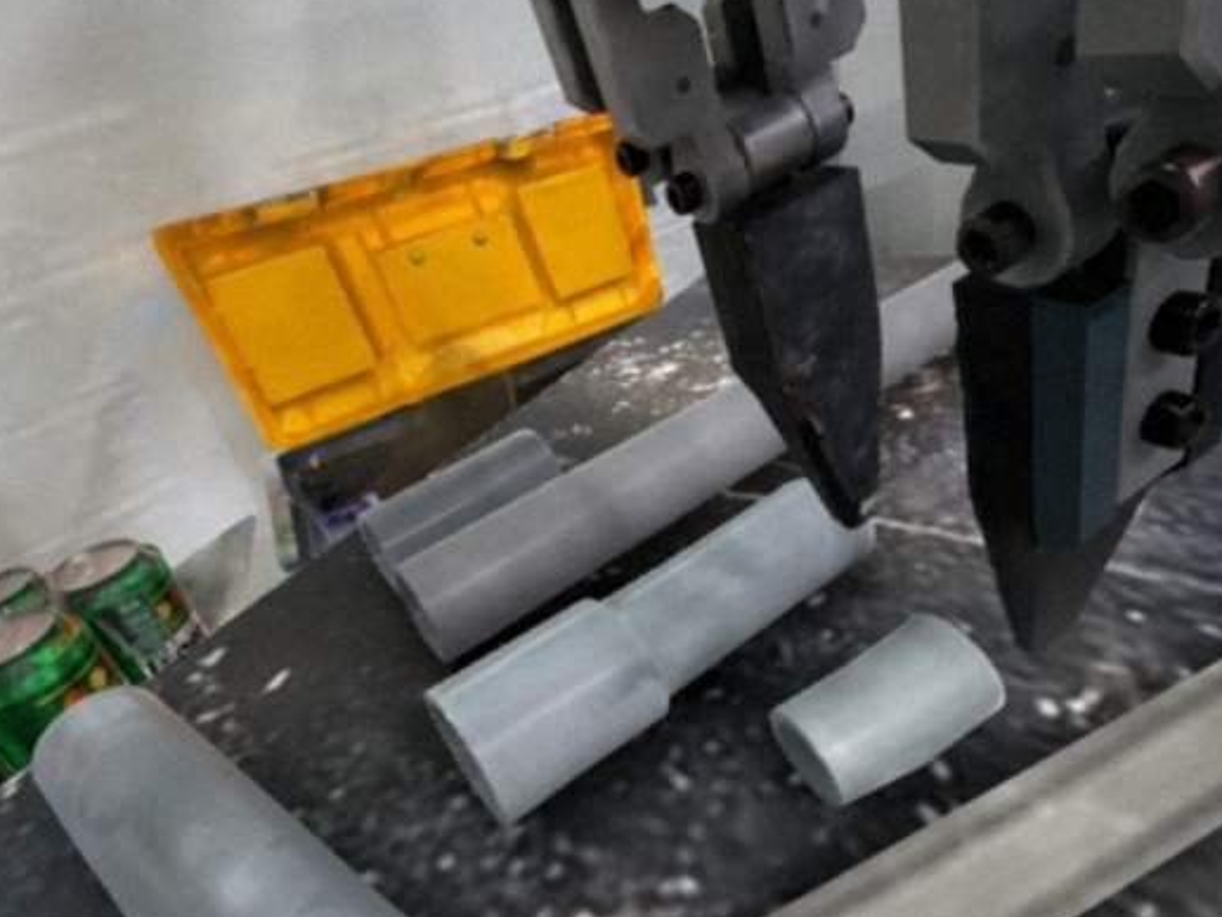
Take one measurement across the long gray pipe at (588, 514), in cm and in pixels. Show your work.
Actual size ≈ 2.6 cm
Edges: (564, 475), (615, 557)
Size in the image = √((615 − 564)² + (557 − 475)²) = 97 px
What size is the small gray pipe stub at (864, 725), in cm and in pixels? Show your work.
Actual size ≈ 4.0 cm
Edges: (796, 771), (980, 650)
Size in the image = √((980 − 796)² + (771 − 650)²) = 220 px
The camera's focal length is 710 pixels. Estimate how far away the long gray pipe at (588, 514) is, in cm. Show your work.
Depth = focal length × actual size / size in the image = 710 × 2.6 / 97 = 19.0 cm
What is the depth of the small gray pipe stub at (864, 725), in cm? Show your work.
Depth = focal length × actual size / size in the image = 710 × 4.0 / 220 = 12.9 cm
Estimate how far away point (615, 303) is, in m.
0.627
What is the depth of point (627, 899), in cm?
11.9
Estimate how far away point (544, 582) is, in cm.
17.5
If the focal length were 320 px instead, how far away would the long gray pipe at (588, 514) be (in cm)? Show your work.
Depth = focal length × actual size / size in the image = 320 × 2.6 / 97 = 8.6 cm
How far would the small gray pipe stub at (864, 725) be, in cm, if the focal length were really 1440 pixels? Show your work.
Depth = focal length × actual size / size in the image = 1440 × 4.0 / 220 = 26.2 cm
